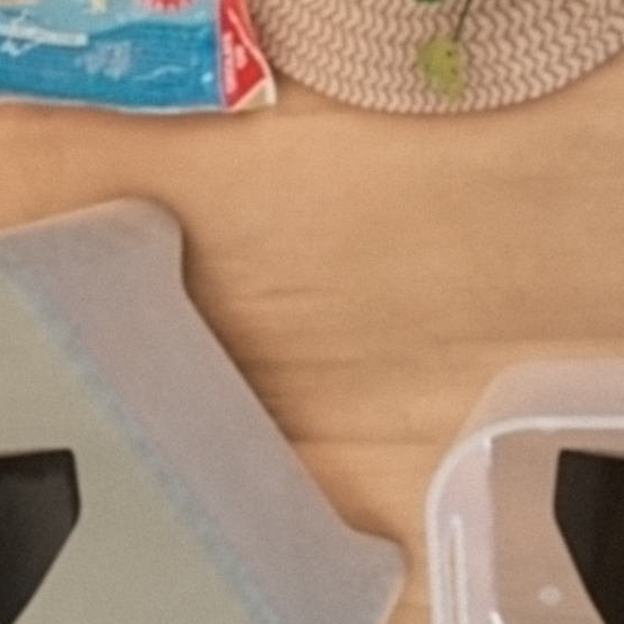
Please tell me the depth of the blue granola bar at 195,23 as seen from the camera. Answer: 207 millimeters
what is distance of the spot at pixel 370,608 to the camera Answer: 208 millimeters
Not the pixel distance, the real one: how far is the blue granola bar at 195,23 from the spot at pixel 80,551? Answer: 164 millimeters
the depth at the spot at pixel 85,502? Answer: 180 millimeters
The spot at pixel 329,68 is how far from the camera? Answer: 216 millimeters
how far away is the spot at pixel 154,457 from the camera in this shot Answer: 174 millimeters
